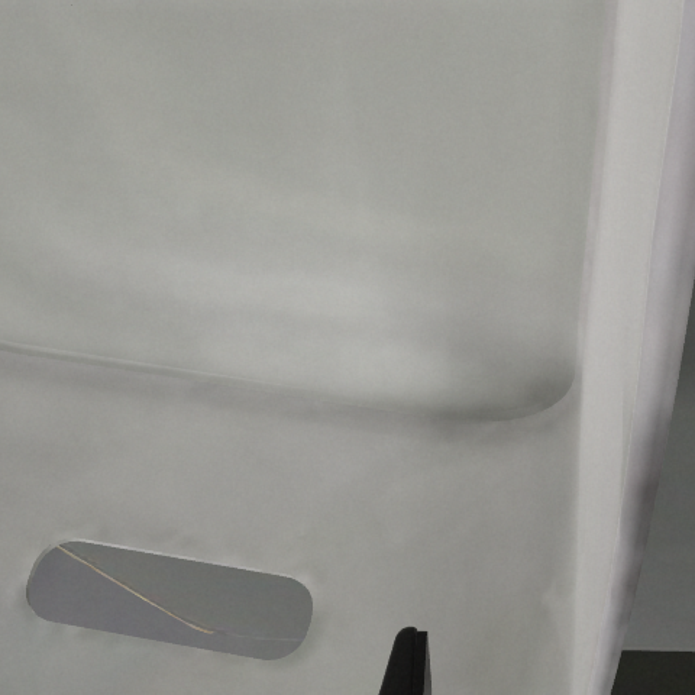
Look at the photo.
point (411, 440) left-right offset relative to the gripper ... 3.2 cm left
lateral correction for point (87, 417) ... Left
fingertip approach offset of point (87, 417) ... 15.0 cm
